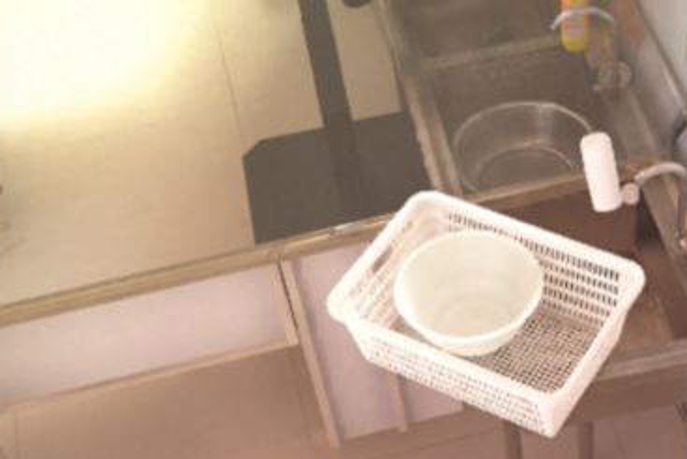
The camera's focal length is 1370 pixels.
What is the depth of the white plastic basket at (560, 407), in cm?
283.3
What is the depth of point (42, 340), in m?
3.186
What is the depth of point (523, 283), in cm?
290.4
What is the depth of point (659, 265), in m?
3.171
